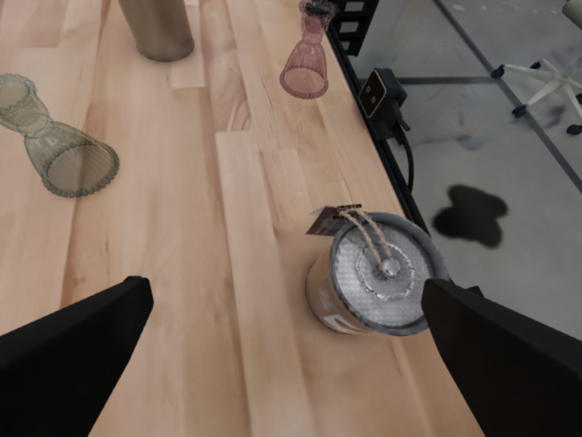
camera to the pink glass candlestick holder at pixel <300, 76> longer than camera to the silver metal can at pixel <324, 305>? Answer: yep
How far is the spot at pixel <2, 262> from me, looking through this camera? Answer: 20.9 cm
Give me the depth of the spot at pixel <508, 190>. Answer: 139.2 cm
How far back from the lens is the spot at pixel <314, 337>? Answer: 21.3 cm
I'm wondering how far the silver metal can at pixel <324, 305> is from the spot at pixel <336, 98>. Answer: 28.7 cm
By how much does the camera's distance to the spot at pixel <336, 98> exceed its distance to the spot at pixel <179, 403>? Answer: 15.9 cm
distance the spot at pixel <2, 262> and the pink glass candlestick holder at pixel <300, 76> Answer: 35.3 cm
